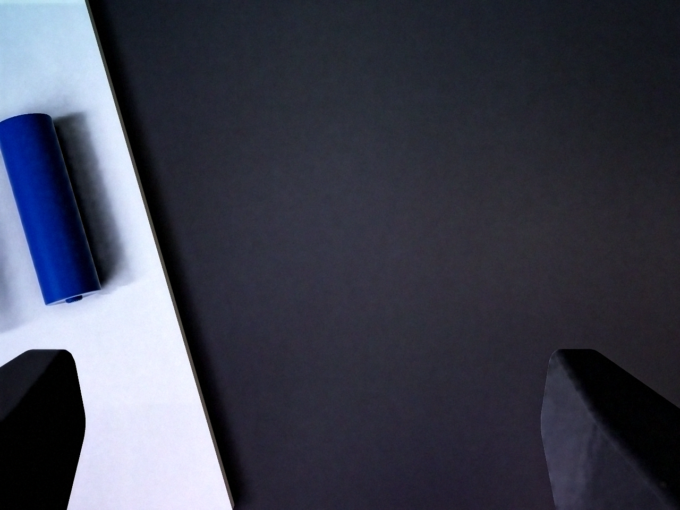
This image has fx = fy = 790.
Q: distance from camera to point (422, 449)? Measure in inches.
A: 8.9
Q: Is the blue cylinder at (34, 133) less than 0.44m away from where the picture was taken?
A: Yes
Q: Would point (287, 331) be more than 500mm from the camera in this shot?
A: No
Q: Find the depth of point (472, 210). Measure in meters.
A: 0.232
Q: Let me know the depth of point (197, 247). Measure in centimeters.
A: 22.8
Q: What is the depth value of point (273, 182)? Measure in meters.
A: 0.230
